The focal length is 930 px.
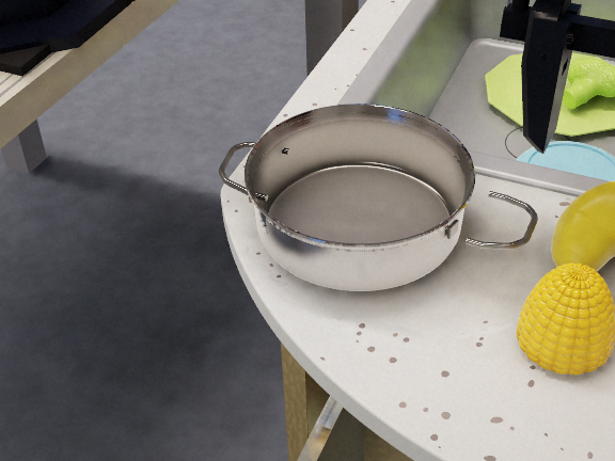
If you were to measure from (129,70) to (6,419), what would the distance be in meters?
0.68

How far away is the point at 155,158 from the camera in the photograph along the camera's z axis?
1315 mm

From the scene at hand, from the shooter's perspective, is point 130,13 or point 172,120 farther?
point 172,120

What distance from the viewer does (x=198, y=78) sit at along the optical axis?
1470 mm

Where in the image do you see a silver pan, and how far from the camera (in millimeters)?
(311, 168), 448 millimeters

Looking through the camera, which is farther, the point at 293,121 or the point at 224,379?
the point at 224,379

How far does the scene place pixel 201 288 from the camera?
3.669 feet

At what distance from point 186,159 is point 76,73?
0.78 m

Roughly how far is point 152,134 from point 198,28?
312 mm

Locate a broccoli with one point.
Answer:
[586,84]

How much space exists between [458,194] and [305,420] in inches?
10.34

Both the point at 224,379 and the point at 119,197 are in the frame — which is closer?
the point at 224,379

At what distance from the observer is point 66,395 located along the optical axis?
1002mm

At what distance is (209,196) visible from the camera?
1.25 meters

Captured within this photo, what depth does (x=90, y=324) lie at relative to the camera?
3.538ft

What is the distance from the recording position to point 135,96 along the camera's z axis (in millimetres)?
1436

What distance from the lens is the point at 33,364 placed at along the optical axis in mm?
1036

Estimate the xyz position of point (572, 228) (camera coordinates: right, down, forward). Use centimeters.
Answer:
(10.9, -0.1, 38.1)

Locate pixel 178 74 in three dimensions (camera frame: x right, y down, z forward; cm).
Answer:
(-20.4, -24.8, 148.1)
